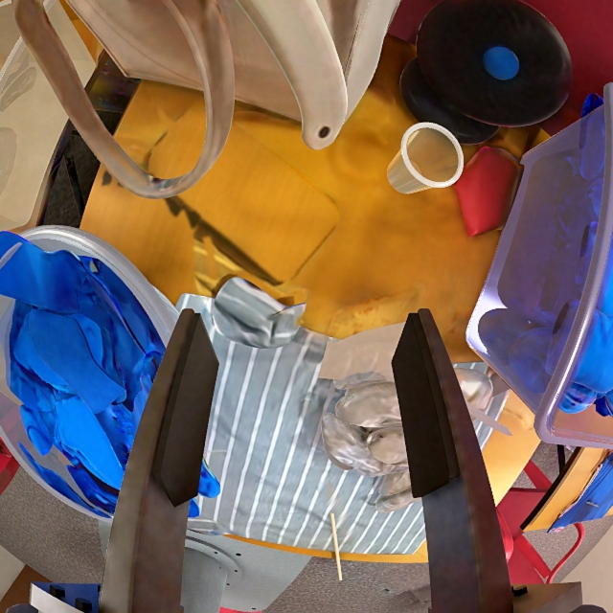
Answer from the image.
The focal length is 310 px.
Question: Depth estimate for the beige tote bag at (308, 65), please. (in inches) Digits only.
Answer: 2.5

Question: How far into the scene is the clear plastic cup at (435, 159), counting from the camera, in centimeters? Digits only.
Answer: 21.4

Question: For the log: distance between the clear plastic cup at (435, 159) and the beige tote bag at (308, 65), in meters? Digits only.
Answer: 0.192

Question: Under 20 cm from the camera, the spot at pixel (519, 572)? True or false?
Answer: False.

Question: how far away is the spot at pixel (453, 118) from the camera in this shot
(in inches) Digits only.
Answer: 8.4

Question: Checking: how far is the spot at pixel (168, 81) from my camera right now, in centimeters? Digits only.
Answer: 20.6

